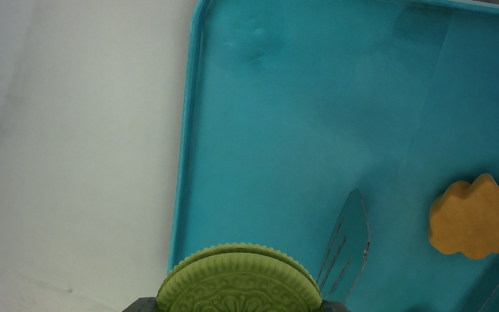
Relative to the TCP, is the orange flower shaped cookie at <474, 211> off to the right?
Yes
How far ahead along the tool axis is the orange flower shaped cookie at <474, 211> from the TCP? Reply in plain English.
About 79 millimetres along the axis.
